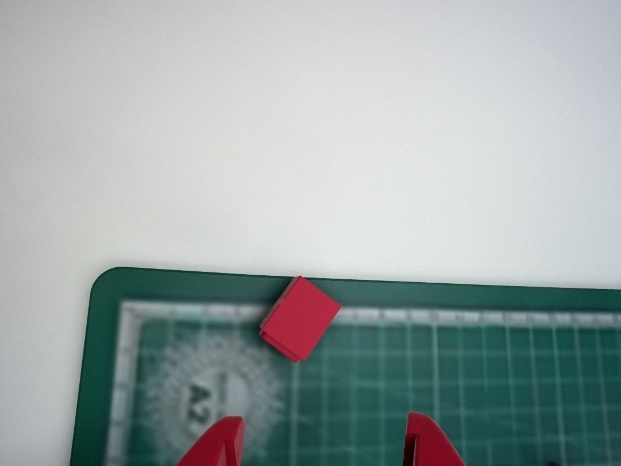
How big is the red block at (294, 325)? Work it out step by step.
Physical size ≈ 2.1 cm
Endpoints: (277, 349), (320, 290)
Apparent size = √((320 − 277)² + (349 − 290)²) = 73 px
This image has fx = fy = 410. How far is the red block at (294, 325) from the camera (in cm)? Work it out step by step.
Distance = focal length × physical size ÷ apparent size = 410 × 2.1 ÷ 73 = 11.8 cm
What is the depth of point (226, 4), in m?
0.159
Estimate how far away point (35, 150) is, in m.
0.135
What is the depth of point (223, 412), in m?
0.130
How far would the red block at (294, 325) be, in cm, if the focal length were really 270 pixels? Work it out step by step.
Distance = focal length × physical size ÷ apparent size = 270 × 2.1 ÷ 73 = 7.8 cm
